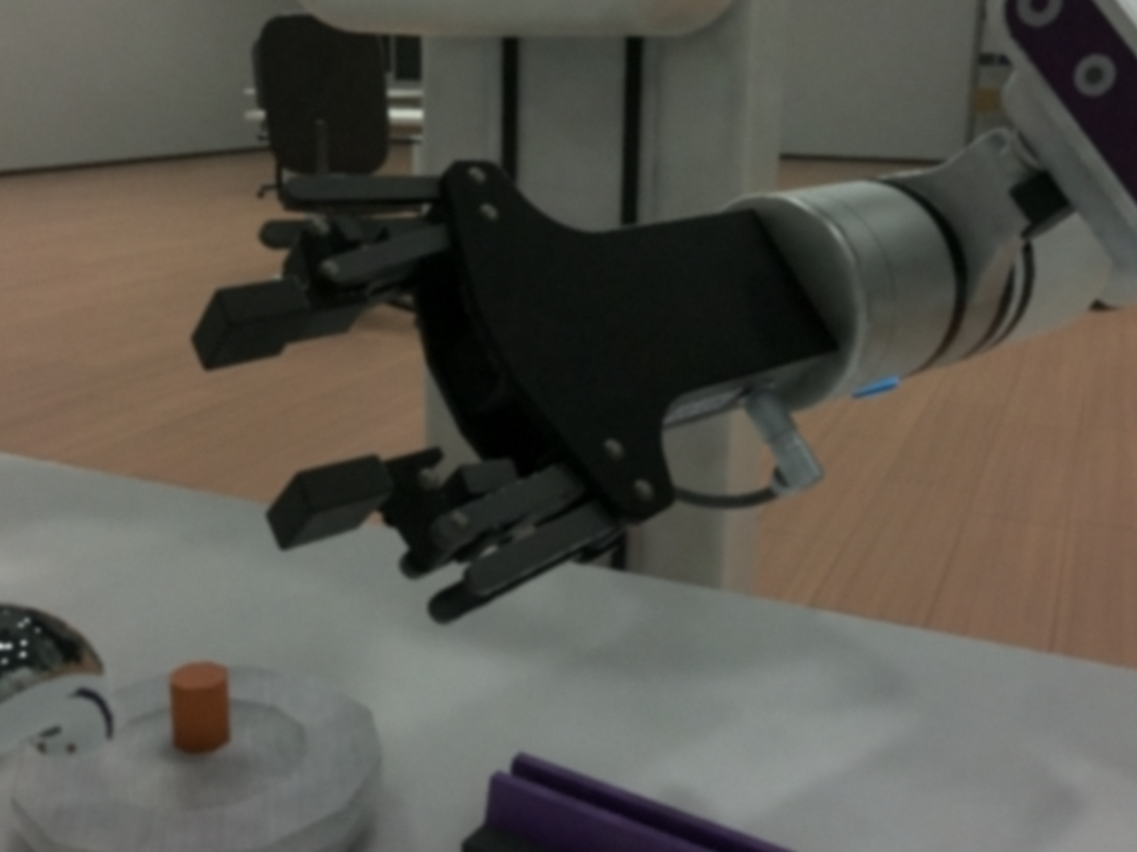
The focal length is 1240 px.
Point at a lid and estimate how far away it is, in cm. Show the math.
Location: (171, 793)
Endpoints: (11, 799), (380, 751)
Size in the image = √((380 - 11)² + (799 - 751)²) = 372 px
Physical size ≈ 10.0 cm
Distance from the camera = focal length · physical size / size in the image = 1240 · 10.0 / 372 = 33.3 cm
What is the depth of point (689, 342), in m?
0.282
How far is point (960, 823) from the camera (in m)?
0.365
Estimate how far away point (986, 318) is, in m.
0.341
